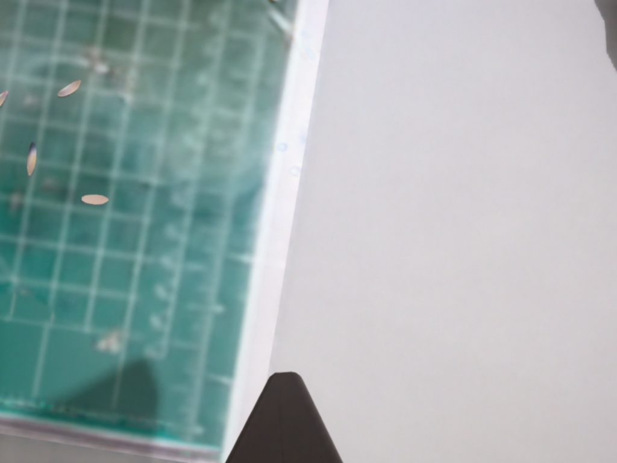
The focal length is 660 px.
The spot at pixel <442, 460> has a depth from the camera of 209 millimetres.
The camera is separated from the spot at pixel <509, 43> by 211 millimetres.
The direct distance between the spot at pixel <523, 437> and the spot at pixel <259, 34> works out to 152 millimetres.
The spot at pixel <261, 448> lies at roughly 80 millimetres from the camera.
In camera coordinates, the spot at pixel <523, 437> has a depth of 209 millimetres.
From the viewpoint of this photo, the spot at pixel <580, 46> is 212 millimetres away.
